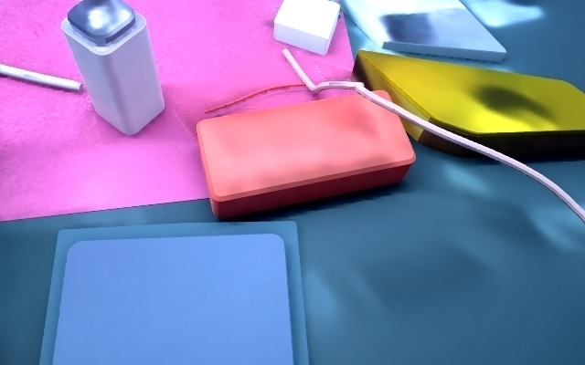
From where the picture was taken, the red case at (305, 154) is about 43.1 cm away.
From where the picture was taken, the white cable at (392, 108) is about 41.9 cm away.
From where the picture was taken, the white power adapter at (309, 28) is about 51.7 cm away.
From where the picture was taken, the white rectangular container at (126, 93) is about 42.2 cm away.
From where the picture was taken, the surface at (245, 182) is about 41.3 cm away.
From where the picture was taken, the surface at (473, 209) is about 46.5 cm away.
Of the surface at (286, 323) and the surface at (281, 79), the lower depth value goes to the surface at (286, 323).
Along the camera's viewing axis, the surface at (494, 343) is 40.9 cm out.
